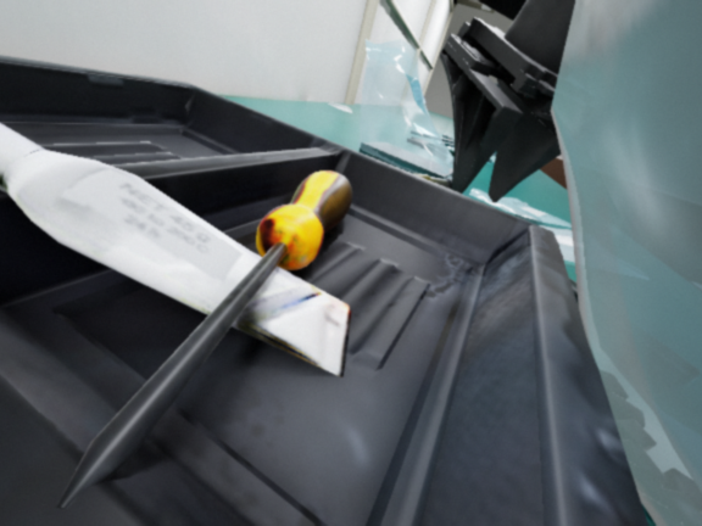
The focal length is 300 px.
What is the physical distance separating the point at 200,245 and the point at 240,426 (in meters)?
0.056

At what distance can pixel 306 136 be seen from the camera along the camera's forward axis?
0.250m

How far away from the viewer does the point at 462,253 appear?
0.691 ft

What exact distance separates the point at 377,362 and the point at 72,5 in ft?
1.449

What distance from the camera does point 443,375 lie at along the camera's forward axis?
0.113m

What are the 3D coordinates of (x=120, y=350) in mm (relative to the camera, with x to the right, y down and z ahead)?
(-70, 26, 93)

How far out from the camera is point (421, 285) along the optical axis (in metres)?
0.166

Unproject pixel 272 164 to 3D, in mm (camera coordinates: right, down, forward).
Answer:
(-46, -58, 179)

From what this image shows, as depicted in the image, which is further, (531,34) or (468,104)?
(468,104)

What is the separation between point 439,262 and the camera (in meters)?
0.201

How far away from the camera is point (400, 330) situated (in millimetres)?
131

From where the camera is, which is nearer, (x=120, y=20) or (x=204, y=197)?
(x=204, y=197)

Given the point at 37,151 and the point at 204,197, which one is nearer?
the point at 37,151

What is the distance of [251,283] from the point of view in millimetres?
92

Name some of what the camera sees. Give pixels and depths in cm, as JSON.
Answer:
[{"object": "yellow handled screwdriver", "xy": [305, 214], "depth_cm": 13.0}, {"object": "white glue tube", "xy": [183, 253], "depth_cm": 9.3}]

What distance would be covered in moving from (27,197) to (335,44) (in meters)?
0.971

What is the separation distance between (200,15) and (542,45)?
45.6 centimetres

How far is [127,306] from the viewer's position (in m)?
0.107
